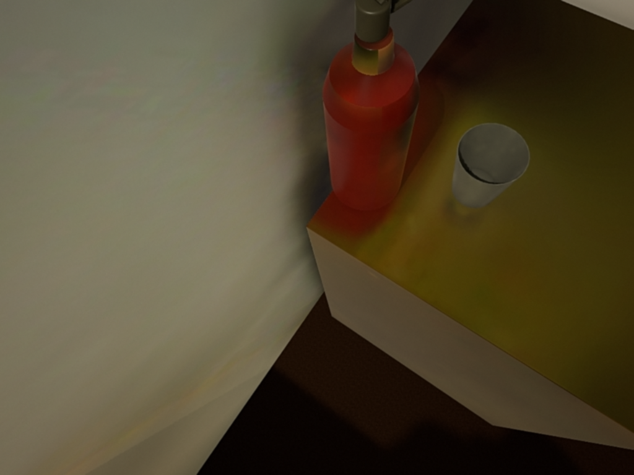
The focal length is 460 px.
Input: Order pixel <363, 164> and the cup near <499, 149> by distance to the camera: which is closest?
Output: pixel <363, 164>
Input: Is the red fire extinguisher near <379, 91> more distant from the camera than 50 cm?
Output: no
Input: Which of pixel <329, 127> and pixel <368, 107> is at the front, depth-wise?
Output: pixel <368, 107>
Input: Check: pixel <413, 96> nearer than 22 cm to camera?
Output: no
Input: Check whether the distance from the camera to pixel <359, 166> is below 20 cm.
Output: no
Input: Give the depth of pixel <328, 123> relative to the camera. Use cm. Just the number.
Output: 40.5
